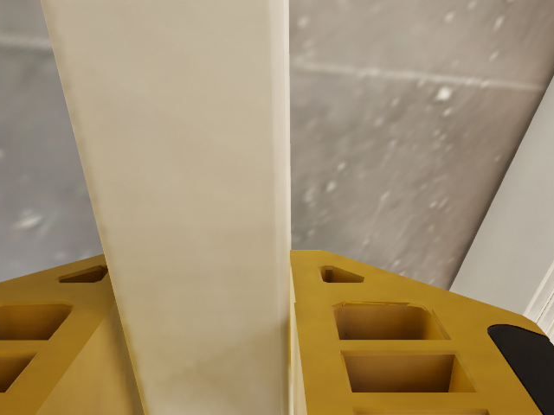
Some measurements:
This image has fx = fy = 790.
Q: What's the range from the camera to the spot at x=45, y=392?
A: 6.9 centimetres
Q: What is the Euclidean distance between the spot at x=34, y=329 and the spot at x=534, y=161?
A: 28.7 centimetres
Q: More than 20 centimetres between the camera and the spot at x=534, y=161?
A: Yes
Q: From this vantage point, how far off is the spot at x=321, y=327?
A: 8.2 centimetres
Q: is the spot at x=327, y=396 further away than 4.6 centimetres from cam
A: Yes
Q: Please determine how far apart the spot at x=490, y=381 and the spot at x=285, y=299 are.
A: 2.3 centimetres
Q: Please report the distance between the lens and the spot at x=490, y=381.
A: 7.0 centimetres
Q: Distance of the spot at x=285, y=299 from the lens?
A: 8.3 centimetres
